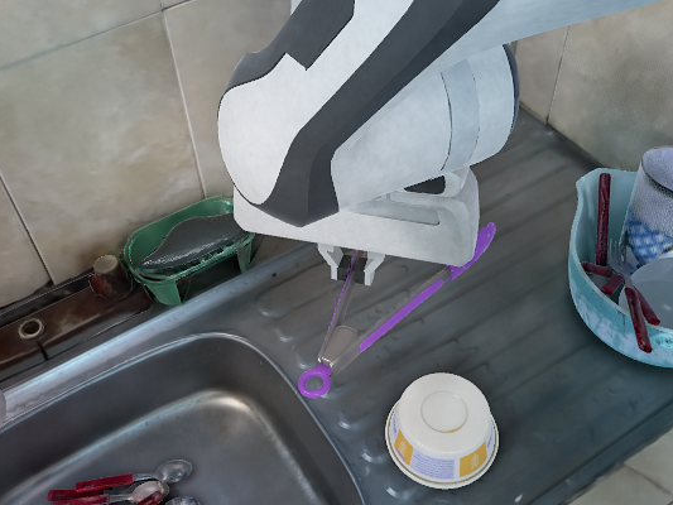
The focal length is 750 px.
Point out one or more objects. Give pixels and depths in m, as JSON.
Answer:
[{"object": "dark grey scourer", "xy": [214, 234], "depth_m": 0.839}, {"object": "white plastic tub", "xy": [427, 422], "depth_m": 0.706}, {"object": "red handled cutlery", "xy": [600, 245], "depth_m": 0.833}]

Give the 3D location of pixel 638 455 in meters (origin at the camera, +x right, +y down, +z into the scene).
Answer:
(0.287, 0.193, 0.718)

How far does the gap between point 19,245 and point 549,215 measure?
0.623 metres

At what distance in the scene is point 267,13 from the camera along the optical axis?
78.2 cm

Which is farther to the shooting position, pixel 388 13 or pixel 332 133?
pixel 332 133

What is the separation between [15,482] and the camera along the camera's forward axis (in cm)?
83.2

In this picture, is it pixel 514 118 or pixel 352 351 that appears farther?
pixel 352 351

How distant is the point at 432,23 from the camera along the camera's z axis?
26.7 cm

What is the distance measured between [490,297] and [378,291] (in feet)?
0.422

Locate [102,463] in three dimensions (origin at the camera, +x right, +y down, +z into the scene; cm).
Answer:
(-27.0, 24.5, 86.0)

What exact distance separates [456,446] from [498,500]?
0.075 meters

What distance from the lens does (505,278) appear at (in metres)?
0.878

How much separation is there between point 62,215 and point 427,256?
42.0 cm

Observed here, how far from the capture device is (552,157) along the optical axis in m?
1.007

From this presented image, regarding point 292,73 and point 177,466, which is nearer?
point 292,73

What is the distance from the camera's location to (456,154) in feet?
1.416

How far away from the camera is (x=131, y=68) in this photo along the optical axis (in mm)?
734

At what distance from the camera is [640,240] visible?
81.6 cm
